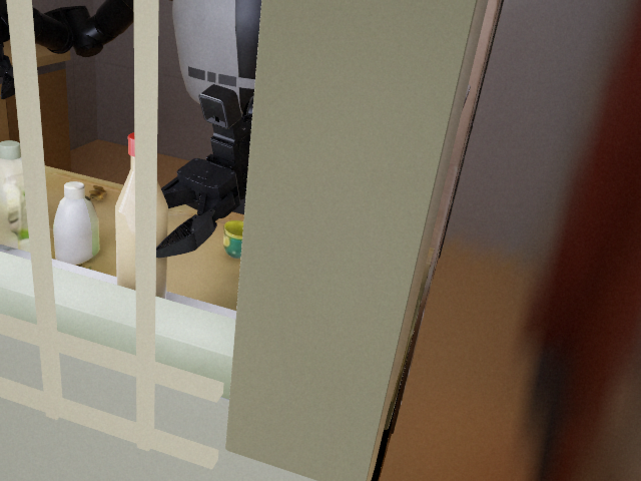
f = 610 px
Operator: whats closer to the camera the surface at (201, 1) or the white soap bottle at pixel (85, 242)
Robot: the white soap bottle at pixel (85, 242)
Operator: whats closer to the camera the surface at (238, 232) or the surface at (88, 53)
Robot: the surface at (238, 232)
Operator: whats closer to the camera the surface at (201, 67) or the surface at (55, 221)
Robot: the surface at (55, 221)
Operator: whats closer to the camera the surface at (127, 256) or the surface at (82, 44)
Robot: the surface at (127, 256)
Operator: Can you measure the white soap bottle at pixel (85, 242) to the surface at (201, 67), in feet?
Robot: about 1.8 feet
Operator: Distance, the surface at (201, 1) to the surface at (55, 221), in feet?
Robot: about 2.0 feet
